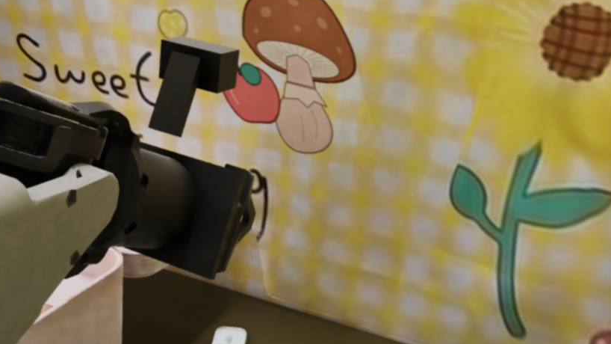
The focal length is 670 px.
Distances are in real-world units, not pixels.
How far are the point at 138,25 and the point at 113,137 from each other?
0.970ft

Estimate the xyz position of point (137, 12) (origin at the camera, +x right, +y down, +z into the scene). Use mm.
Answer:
(-152, -145, 614)

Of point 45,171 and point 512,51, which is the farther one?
point 512,51

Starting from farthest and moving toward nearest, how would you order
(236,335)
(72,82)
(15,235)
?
(72,82) > (236,335) > (15,235)

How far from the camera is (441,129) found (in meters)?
0.58

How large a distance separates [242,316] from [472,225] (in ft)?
0.81

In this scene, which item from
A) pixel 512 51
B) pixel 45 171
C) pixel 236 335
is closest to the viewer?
pixel 45 171

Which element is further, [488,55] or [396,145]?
[396,145]

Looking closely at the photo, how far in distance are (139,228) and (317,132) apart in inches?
10.57

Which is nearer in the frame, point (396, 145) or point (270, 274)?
point (396, 145)

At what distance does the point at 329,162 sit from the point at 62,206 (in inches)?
14.29

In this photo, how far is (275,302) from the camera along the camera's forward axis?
70.2 cm

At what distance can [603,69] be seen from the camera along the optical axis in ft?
1.70

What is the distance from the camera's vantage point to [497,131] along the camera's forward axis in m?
0.55

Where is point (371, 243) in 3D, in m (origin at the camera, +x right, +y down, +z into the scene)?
(0.062, 0.067, 0.629)

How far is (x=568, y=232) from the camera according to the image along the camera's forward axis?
561mm

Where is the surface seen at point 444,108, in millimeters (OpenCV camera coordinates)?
(118, -54, 570)

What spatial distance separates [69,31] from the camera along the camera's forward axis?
2.105 feet

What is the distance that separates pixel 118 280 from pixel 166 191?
0.15 m

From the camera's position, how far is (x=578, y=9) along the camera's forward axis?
0.51m

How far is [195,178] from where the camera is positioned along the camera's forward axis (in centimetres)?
40.4

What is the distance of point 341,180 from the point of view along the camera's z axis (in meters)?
0.61

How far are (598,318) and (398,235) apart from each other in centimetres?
18.6
